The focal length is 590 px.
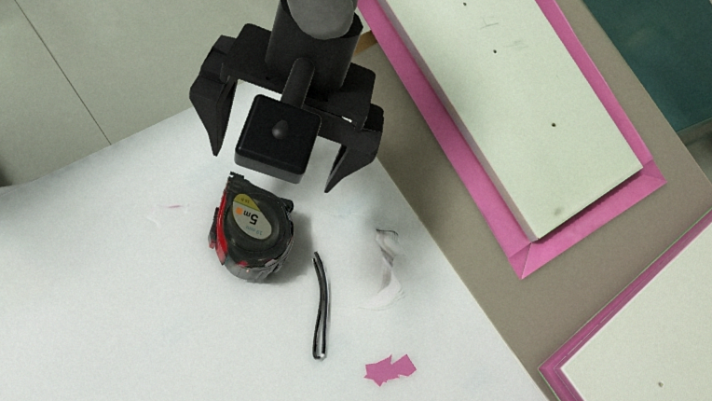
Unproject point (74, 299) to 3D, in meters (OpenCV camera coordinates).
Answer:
(-0.230, 0.082, 0.516)

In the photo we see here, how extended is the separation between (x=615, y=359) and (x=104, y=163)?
0.518m

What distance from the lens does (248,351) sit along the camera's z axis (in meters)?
0.532

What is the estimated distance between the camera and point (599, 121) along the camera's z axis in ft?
2.157

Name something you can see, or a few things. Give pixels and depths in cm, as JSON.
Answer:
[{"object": "white board", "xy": [486, 91], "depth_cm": 63.6}, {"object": "pink scrap", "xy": [383, 370], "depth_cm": 54.8}, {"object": "pink-edged white panel", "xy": [554, 381], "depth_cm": 56.5}]

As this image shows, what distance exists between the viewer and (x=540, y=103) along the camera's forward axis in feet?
2.121

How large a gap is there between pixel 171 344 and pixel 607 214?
469 mm

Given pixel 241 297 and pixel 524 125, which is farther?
pixel 524 125

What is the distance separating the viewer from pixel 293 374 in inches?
21.03

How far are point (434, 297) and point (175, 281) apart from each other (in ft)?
0.785

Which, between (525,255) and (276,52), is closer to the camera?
(276,52)

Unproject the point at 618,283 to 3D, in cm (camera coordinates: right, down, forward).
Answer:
(29.2, 9.2, 62.8)

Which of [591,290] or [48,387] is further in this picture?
[591,290]

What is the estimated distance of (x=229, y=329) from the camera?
0.534m

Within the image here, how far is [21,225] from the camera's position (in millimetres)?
526

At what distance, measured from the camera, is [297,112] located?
36.4 cm

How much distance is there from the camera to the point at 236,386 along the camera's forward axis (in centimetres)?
52.2

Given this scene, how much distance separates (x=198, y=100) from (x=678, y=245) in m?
0.534
